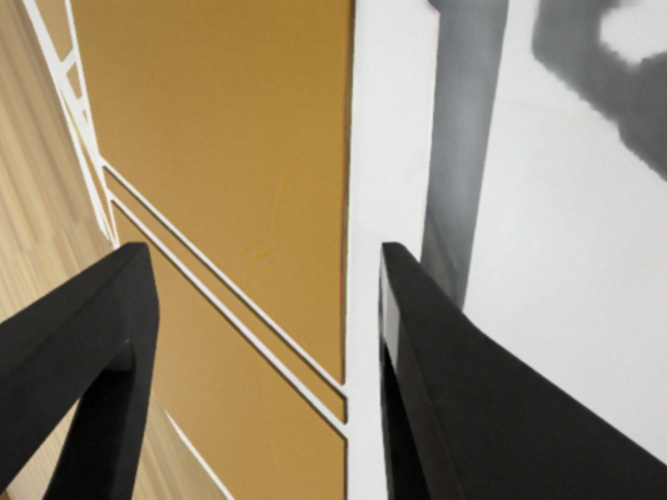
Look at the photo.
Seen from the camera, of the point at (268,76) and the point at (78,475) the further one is the point at (268,76).
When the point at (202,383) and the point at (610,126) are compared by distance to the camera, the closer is the point at (610,126).
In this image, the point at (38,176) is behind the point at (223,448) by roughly 180mm.
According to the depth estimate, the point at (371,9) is 148mm from the camera.
